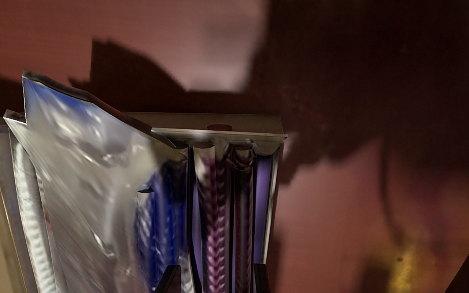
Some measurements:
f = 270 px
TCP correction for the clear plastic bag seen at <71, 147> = left: 0.087 metres; up: 0.073 metres
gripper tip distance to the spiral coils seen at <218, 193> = 0.049 metres
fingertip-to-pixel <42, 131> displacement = left: 0.104 metres; up: 0.083 metres; forward: 0.012 metres
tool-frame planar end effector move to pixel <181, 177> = left: 0.024 metres; up: 0.054 metres
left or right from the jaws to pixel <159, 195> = left
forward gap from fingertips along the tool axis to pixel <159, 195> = 0.023 metres
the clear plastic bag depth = 0.163 metres
